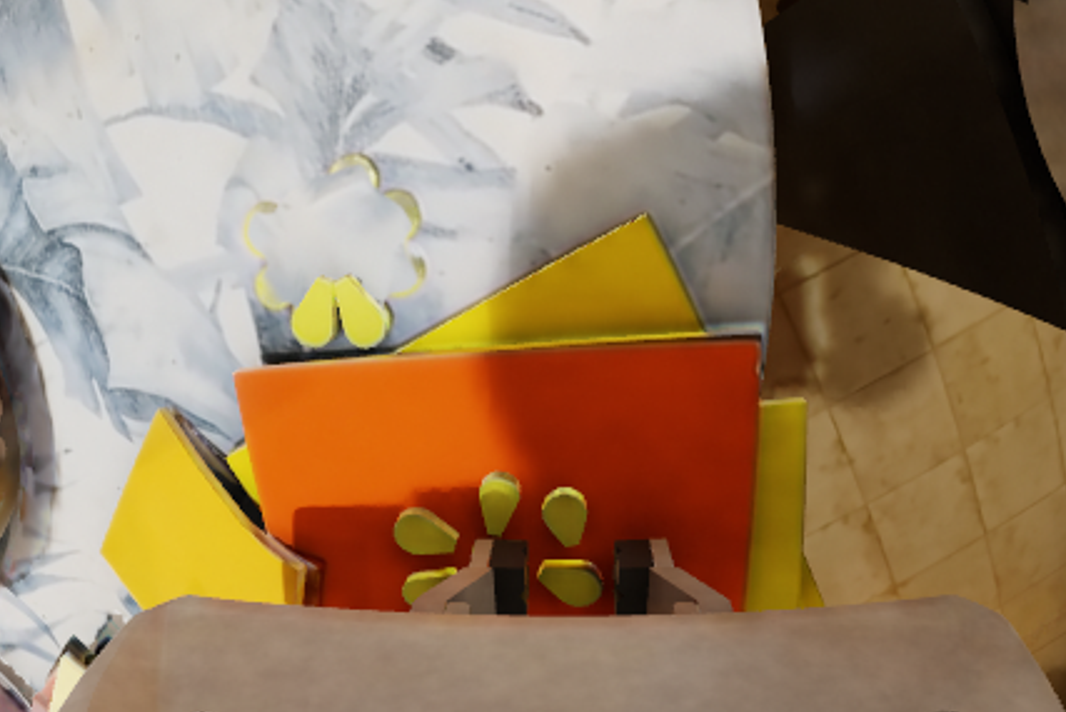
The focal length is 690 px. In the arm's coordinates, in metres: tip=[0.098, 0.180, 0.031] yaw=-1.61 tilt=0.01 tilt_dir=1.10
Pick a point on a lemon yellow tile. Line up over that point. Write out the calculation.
Lemon yellow tile: pixel (780, 453)
Spot straight below the gripper: (571, 551)
Offset right in the image ≈ 0.060 m
Offset up in the image ≈ 0.028 m
Image right, in the arm's axes = (cos(yaw), sin(yaw)) = (cos(-1.61), sin(-1.61)) = (-0.039, -0.999)
Image up, in the arm's axes = (-sin(yaw), cos(yaw)) = (0.999, -0.039)
Move = offset right × image right + offset up × image up = 0.060 × (-0.039, -0.999) + 0.028 × (0.999, -0.039) = (0.026, -0.061) m
Goal = tip + move = (0.098, 0.180) + (0.026, -0.061) = (0.124, 0.119) m
Distance to move = √(0.026² + (-0.061)²) = 0.066 m
Already lined up (within 0.02 m)? 0.066 ≥ 0.02, so no
